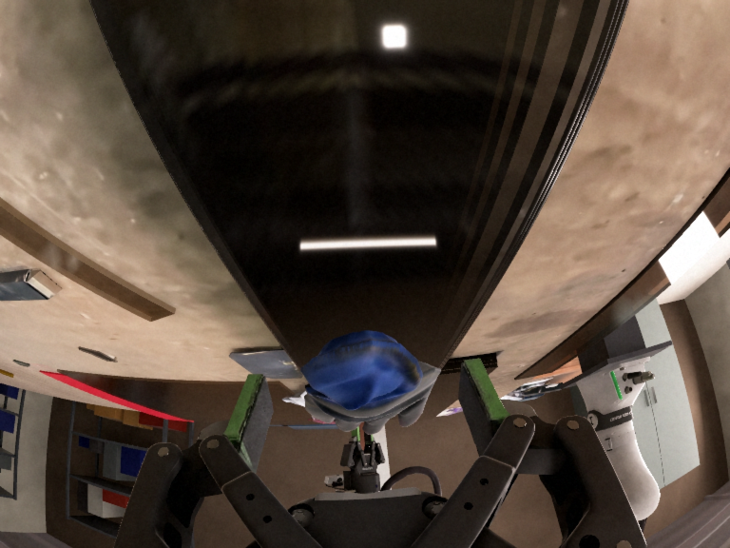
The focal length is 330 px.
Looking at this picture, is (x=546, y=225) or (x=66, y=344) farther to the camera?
(x=66, y=344)

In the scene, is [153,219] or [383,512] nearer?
[383,512]

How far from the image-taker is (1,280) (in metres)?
0.171

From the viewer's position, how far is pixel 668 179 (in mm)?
145

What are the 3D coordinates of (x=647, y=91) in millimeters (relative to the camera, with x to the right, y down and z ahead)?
(130, -84, 98)

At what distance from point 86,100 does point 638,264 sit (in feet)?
1.316

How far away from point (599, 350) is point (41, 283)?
3.244ft

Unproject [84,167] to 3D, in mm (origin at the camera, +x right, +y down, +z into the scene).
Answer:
(-138, -52, 118)

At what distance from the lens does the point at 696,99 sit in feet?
0.307

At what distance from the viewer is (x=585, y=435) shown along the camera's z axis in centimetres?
8.3

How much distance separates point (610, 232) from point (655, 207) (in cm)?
4.1

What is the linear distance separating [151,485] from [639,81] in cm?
24.2

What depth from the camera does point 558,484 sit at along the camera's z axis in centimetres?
8.8

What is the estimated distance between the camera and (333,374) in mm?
131

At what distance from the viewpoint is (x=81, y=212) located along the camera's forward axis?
0.465 feet

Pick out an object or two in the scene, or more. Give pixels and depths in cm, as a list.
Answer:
- work glove (357, 366): 12.9 cm
- dark profile bar (38, 284): 18.5 cm
- long brown strip (673, 267): 23.9 cm

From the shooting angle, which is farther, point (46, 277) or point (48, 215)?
point (46, 277)

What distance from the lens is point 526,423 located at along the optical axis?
0.095 m
